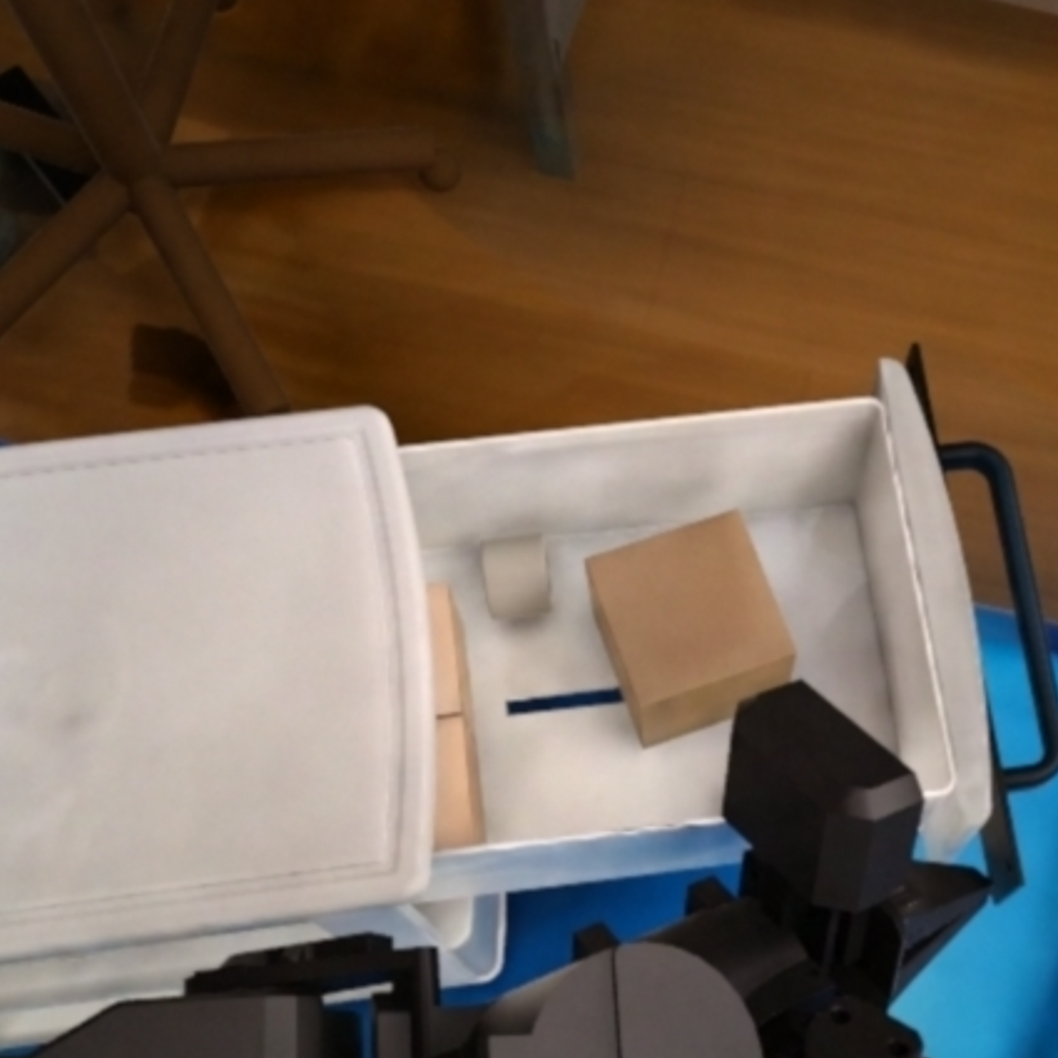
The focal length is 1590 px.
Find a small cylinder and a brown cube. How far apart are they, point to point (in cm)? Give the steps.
Small cylinder: pixel (511, 583), depth ≈ 59.0 cm
Brown cube: pixel (710, 646), depth ≈ 55.2 cm
Difference across the image ≈ 7.8 cm
Depth difference = 59.0 - 55.2 = 3.8 cm
Straight-line distance = √(difference across the image² + depth difference²) = √(7.8² + 3.8²) = 8.7 cm
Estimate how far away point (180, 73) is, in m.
1.572
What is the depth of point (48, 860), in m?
0.481
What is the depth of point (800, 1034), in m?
0.428
